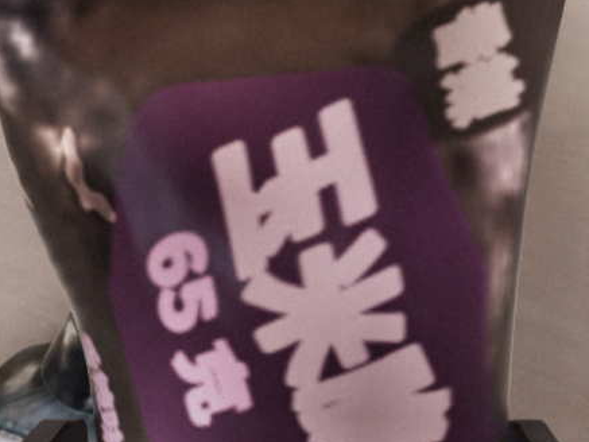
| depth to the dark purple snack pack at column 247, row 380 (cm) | 7.0 |
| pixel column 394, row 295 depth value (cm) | 6.6 |
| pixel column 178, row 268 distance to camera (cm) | 6.8 |
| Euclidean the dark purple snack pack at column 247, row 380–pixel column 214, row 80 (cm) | 4.5 |
